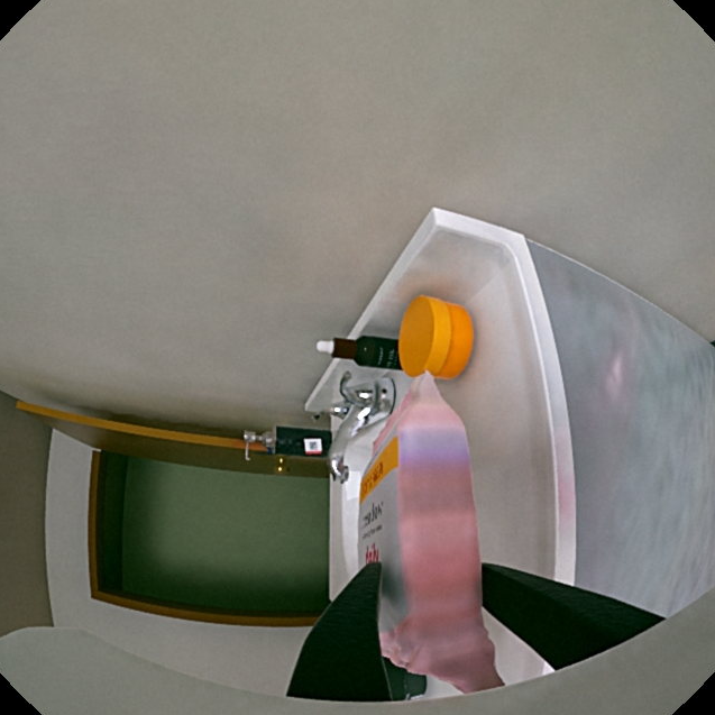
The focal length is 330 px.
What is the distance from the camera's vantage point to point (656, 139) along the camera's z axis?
0.129 meters

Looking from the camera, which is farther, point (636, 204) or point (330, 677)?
point (636, 204)

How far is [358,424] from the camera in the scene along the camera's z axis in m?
0.449

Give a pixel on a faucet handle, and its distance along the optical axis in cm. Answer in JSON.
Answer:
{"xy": [368, 393], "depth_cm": 42.0}

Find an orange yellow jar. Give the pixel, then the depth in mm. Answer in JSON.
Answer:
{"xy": [463, 338], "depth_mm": 264}

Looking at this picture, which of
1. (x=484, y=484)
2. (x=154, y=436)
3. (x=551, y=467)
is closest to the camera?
(x=551, y=467)

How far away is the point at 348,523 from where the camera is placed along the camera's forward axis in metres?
0.589

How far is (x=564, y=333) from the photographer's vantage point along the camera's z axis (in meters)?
0.211

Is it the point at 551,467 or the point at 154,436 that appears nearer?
the point at 551,467

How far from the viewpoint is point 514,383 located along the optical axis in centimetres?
21.4

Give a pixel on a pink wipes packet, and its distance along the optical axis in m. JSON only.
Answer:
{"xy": [436, 492], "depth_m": 0.123}

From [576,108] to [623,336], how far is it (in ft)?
0.699

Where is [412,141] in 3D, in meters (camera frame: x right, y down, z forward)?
(0.036, -0.139, 0.178)

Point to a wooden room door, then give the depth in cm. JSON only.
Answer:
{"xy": [199, 454], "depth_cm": 119.3}

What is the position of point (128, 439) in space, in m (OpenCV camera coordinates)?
(-0.884, 0.317, 1.029)

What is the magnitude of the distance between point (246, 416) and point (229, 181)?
2.868 feet

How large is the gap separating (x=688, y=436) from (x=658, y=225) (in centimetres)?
25.1

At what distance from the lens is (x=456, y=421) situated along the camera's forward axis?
0.143m

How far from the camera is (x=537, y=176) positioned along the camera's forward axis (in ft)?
0.628

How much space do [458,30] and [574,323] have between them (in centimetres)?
21.9

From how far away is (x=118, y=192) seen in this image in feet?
0.634
